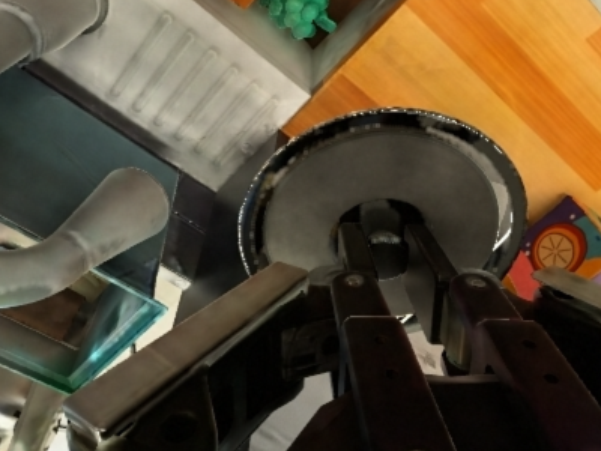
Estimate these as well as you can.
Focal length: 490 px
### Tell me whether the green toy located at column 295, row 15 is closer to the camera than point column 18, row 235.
no

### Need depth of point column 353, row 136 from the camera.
14.9 cm

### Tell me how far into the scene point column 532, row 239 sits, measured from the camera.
39.7 cm

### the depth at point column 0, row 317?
27.2 cm

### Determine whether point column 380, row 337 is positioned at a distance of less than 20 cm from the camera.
yes

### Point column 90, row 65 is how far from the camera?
32.7 cm

